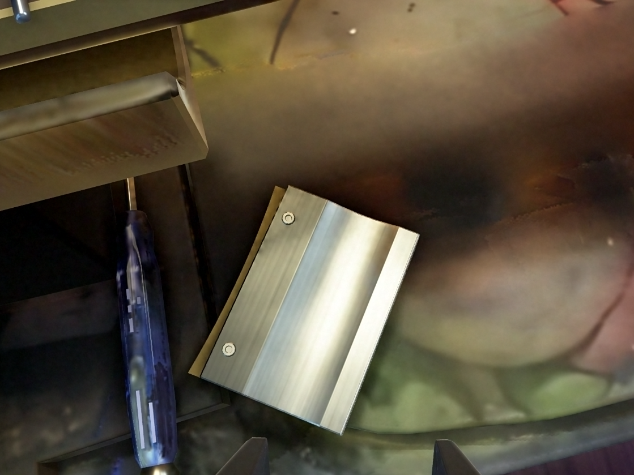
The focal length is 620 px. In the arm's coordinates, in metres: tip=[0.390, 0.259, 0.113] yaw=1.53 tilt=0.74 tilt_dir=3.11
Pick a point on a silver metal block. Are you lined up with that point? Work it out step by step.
Silver metal block: pixel (307, 366)
Going straight down, the gripper lands at: (355, 452)
Error right in the image ≈ -0.014 m
Error up in the image ≈ 0.024 m
Image right, in the arm's axes = (cos(yaw), sin(yaw)) = (cos(1.53), sin(1.53)) = (0.041, 0.999)
Image up, in the arm's axes = (-sin(yaw), cos(yaw)) = (-0.999, 0.041)
Move = error right × image right + error up × image up = -0.014 × (0.041, 0.999) + 0.024 × (-0.999, 0.041) = (-0.025, -0.013) m
Target = tip + move = (0.390, 0.259) + (-0.025, -0.013) = (0.365, 0.246) m
Distance to move = √((-0.025)² + (-0.013)²) = 0.028 m
Lined up (within 0.02 m)? 0.028 ≥ 0.02, so no
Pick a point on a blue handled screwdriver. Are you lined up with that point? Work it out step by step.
Blue handled screwdriver: pixel (137, 349)
Going straight down, the gripper lands at: (355, 452)
Error right in the image ≈ -0.063 m
Error up in the image ≈ 0.028 m
Image right, in the arm's axes = (cos(yaw), sin(yaw)) = (cos(1.53), sin(1.53)) = (0.041, 0.999)
Image up, in the arm's axes = (-sin(yaw), cos(yaw)) = (-0.999, 0.041)
Move = error right × image right + error up × image up = -0.063 × (0.041, 0.999) + 0.028 × (-0.999, 0.041) = (-0.031, -0.062) m
Target = tip + move = (0.390, 0.259) + (-0.031, -0.062) = (0.359, 0.197) m
Distance to move = √((-0.031)² + (-0.062)²) = 0.069 m
Lined up (within 0.02 m)? 0.069 ≥ 0.02, so no
